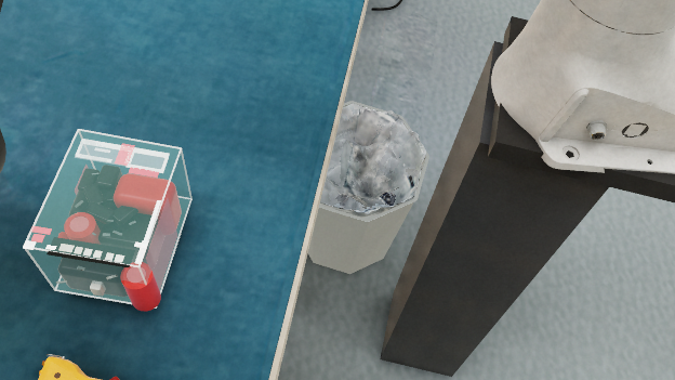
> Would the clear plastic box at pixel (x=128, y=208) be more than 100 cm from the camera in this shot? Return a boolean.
False
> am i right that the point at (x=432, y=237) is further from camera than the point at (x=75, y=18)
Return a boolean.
True
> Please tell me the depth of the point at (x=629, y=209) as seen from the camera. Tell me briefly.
Looking through the camera, the point at (x=629, y=209) is about 148.0 cm away.
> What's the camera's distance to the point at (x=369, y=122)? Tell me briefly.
The distance between the lens and the point at (x=369, y=122) is 123.5 cm.
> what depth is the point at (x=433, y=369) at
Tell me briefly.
The point at (x=433, y=369) sits 123.9 cm from the camera.
